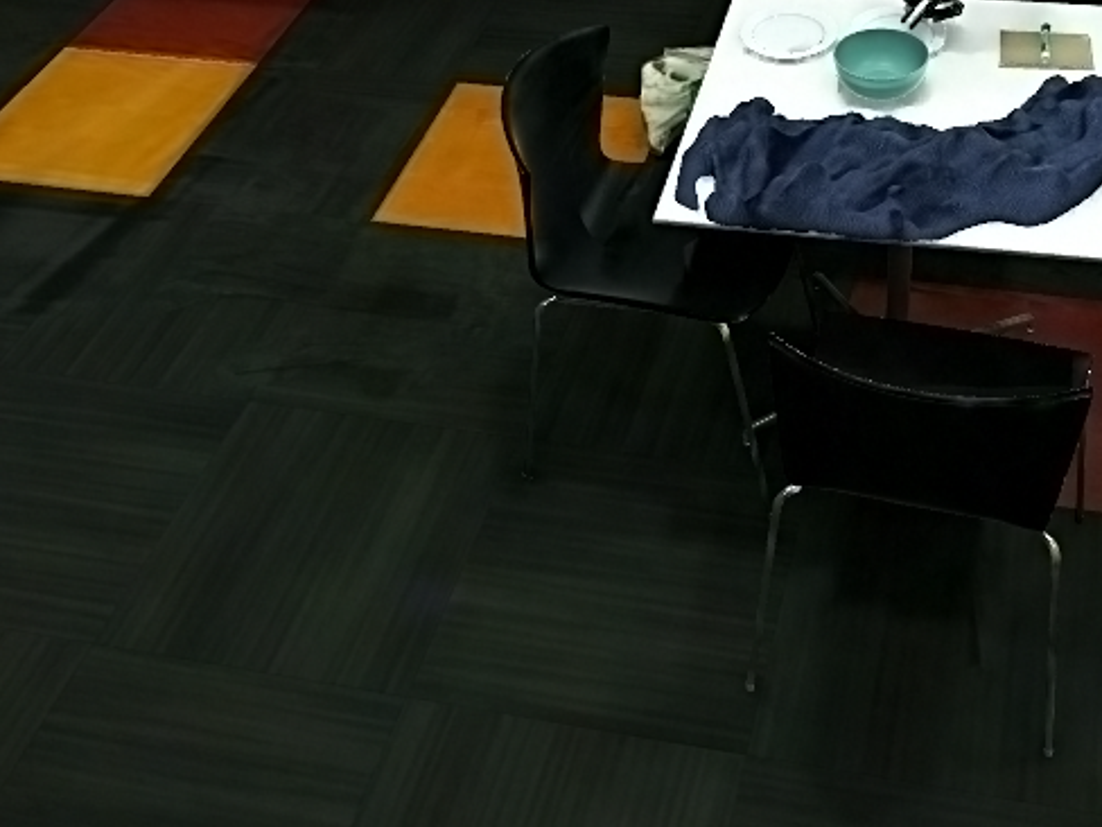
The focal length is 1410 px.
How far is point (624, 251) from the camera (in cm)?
270.1
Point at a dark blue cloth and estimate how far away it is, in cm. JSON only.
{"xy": [890, 170], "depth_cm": 228.2}
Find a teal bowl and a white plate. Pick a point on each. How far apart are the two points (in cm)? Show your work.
Teal bowl: pixel (866, 71), depth ≈ 259.3 cm
White plate: pixel (780, 41), depth ≈ 268.1 cm
Difference in the image plane ≈ 17.1 cm
Depth difference = 268.1 - 259.3 = 8.8 cm
Distance = sqrt(difference in the image plane^2 + depth difference^2) = sqrt(17.1^2 + 8.8^2) = 19.2 cm
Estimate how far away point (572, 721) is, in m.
2.437
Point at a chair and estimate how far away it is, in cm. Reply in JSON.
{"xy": [644, 265], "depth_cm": 266.2}
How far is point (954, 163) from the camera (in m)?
2.260
